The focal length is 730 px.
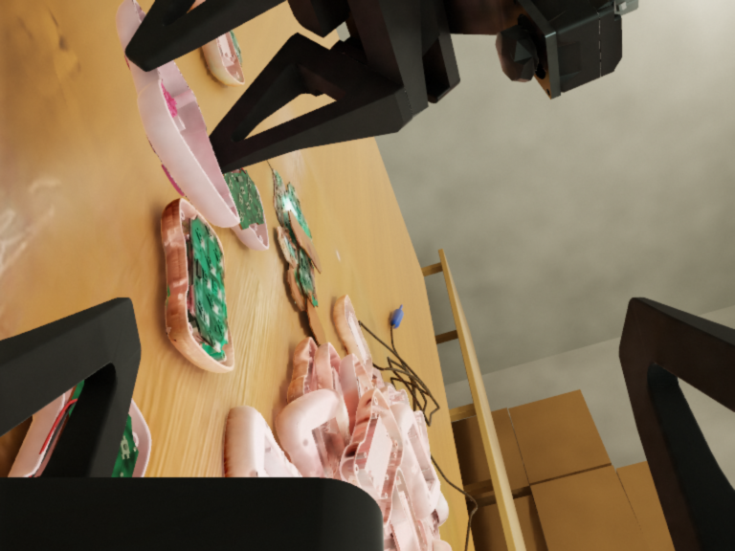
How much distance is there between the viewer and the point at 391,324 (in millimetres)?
1093

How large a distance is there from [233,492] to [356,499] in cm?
1.1

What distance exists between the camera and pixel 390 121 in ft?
0.922

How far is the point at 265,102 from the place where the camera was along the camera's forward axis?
0.959 feet

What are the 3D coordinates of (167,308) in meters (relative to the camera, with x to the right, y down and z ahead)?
(-0.096, 0.016, 0.349)

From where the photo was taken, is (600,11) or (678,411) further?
(600,11)

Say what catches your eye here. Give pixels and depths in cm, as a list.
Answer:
- green board [213, 271]: 39.3 cm
- pale pink top cover [177, 148]: 21.7 cm
- heaped board [312, 253]: 66.4 cm

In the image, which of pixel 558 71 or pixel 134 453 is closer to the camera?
pixel 558 71

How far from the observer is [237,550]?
6.0 centimetres

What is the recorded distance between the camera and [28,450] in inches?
8.48

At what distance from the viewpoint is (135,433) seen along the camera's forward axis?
0.887 ft

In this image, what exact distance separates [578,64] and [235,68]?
1.406 ft

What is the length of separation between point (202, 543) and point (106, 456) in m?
0.079

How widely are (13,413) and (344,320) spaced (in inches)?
24.18

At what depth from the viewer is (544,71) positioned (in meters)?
0.233

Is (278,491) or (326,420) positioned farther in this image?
(326,420)

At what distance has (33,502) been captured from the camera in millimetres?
65

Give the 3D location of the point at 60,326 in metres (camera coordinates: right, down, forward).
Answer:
(-0.050, 0.008, 0.118)
